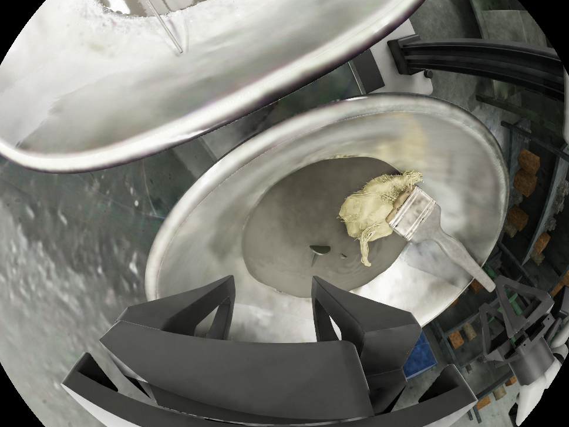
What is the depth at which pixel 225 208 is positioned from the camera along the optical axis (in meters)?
0.14

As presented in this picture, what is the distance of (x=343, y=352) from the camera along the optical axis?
0.04m

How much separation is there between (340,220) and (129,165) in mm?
399

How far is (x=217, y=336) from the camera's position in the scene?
0.315ft

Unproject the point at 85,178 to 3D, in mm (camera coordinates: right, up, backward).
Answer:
(-308, 54, -238)

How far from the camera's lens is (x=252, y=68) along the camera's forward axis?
6.9 centimetres

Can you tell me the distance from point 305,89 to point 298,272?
0.619 ft

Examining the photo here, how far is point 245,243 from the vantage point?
0.21 m

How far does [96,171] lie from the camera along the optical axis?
26.3 cm

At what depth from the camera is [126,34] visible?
8.6 cm

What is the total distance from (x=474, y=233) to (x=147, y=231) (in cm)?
46.6

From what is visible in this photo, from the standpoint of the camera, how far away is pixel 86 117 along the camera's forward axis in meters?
0.07

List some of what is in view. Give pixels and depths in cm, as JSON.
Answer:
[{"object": "yellow bristled brush", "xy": [365, 222], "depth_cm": 19.1}]

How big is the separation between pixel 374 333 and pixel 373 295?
255mm

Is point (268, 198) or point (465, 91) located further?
point (465, 91)

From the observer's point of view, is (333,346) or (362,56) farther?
(362,56)

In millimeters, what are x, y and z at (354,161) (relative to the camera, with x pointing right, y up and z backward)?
(59, 44, -175)

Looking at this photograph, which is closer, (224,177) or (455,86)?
(224,177)
